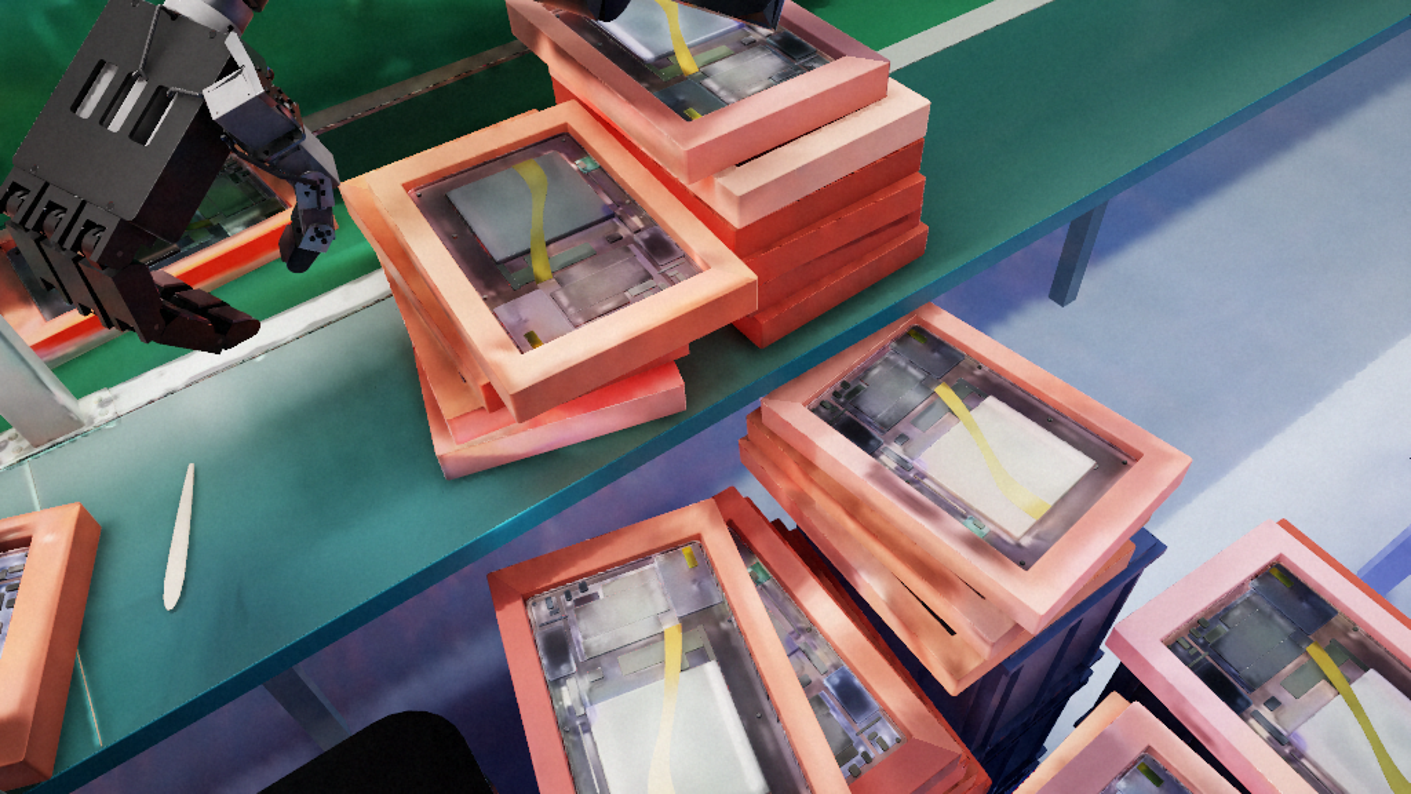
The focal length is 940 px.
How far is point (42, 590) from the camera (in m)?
0.710
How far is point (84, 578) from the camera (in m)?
0.746
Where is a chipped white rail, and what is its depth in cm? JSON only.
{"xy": [368, 294], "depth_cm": 96.8}
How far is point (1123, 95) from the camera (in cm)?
114.7
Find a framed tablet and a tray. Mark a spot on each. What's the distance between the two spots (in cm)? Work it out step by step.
Framed tablet: at (629, 725), depth: about 75.0 cm
Tray: at (611, 357), depth: about 71.1 cm
Difference across the image: about 29.3 cm
Depth difference = 75.0 - 71.1 = 3.9 cm
Straight-line distance = sqrt(difference across the image^2 + depth difference^2) = sqrt(29.3^2 + 3.9^2) = 29.6 cm
